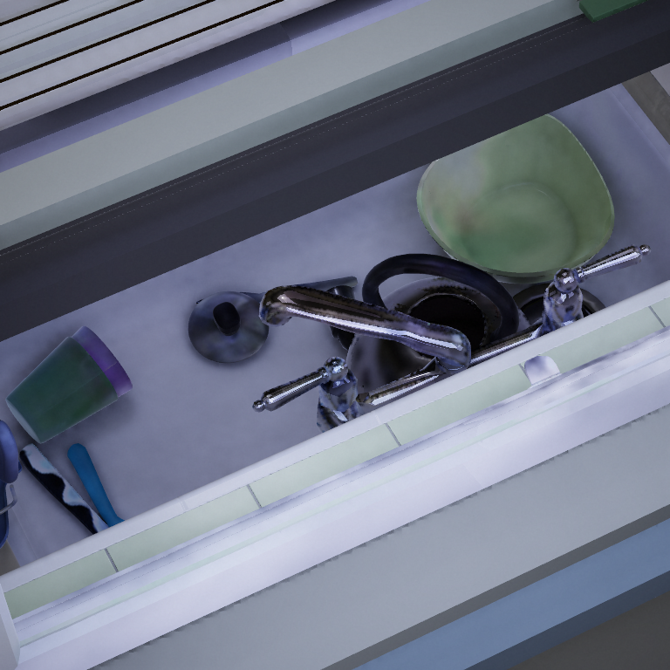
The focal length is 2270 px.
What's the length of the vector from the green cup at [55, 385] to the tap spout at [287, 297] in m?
0.42 metres
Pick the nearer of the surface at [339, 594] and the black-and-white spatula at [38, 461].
the surface at [339, 594]
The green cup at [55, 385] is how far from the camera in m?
2.12 metres
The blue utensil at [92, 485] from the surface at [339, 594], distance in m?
0.61 metres
